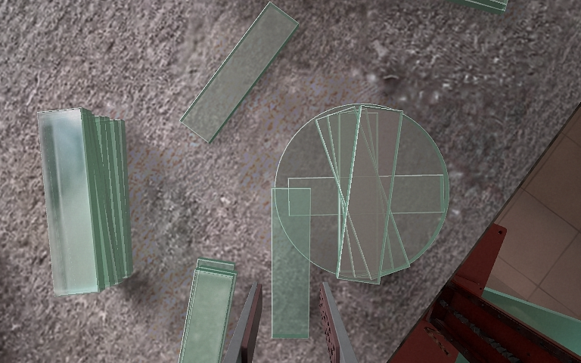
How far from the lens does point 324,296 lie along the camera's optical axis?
0.142m

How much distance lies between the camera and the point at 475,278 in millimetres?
686

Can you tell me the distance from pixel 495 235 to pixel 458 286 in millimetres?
249

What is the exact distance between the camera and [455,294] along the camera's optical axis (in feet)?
2.062

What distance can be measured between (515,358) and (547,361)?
0.044 meters

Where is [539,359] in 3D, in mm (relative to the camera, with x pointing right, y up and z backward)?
(475, -340, -411)

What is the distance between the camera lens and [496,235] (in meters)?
0.686

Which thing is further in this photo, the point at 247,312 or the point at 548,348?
the point at 548,348

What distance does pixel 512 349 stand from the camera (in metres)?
0.456

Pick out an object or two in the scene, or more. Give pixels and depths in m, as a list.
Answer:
- clear glass strip [290, 293]: 0.168 m
- single glass strip [218, 100]: 0.173 m

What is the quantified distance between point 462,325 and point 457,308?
0.138 feet

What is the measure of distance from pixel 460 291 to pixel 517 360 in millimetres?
168

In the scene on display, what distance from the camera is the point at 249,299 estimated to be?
13.7cm

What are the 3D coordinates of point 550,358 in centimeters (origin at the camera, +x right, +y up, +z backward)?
(48.1, -32.7, -39.8)

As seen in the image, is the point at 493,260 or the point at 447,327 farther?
the point at 493,260

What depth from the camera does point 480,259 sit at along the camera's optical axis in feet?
2.252

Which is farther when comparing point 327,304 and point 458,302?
point 458,302

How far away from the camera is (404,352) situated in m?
0.686
